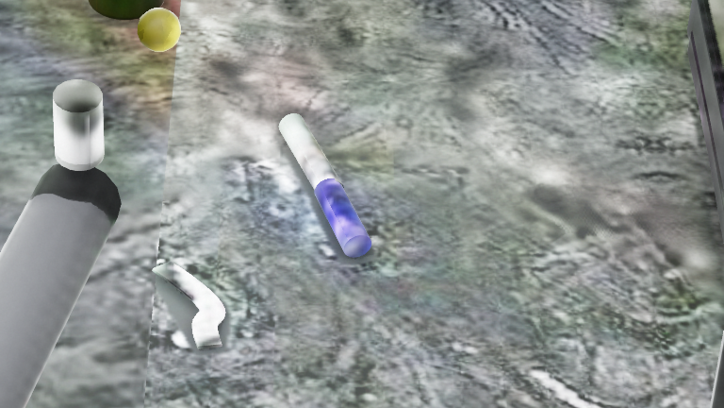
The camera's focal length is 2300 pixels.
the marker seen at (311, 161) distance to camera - 4.8 ft
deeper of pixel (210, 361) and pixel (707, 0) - pixel (707, 0)
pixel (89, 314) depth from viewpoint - 4.5 ft
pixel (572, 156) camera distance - 4.9 ft
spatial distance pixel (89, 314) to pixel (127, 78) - 0.8 ft
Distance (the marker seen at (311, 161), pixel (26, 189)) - 0.6 ft
